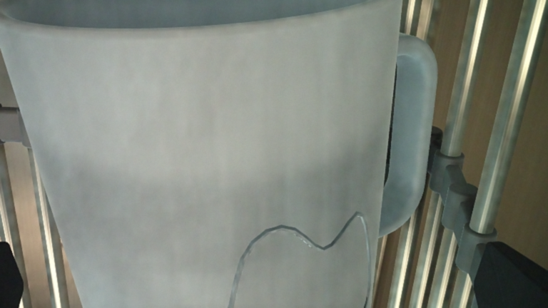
If the jaws kept going straight ahead, would they pass within 3.3 cm of the metal dish rack at pixel (465, 241)? Write 1 for yes and 0 for no.
0

If the jaws kept going straight ahead, would they pass within 3 cm of the spot at (506, 116)? Write 1 for yes and 0 for no.
0

If the jaws kept going straight ahead, would they pass within 4.7 cm of the spot at (424, 295)? Write 1 for yes and 0 for no.
0

you're the gripper. is the spot at (520, 6) less than 40 cm from your fingertips? Write 1 for yes and 0 for no.
1

How far should I advance the hand so its fingertips are level with the metal dish rack at pixel (465, 241)? Answer in cm.
2.5

